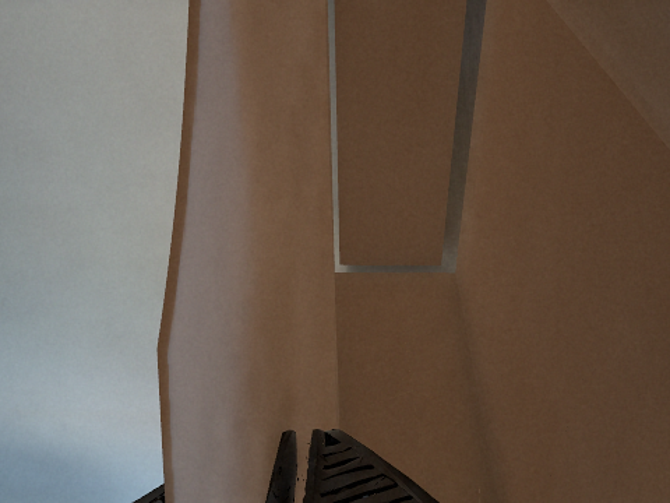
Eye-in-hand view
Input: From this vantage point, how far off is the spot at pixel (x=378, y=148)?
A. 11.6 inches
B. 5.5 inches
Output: A
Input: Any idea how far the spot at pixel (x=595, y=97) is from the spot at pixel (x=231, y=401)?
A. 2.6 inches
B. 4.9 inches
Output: B
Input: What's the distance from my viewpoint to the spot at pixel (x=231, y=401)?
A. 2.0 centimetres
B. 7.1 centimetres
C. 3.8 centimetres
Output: C
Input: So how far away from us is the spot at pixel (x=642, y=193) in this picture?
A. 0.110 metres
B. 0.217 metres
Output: A
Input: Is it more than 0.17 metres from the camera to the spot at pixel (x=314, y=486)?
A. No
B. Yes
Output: A
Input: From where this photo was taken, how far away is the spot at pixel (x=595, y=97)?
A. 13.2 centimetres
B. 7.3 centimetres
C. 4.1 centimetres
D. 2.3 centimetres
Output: A
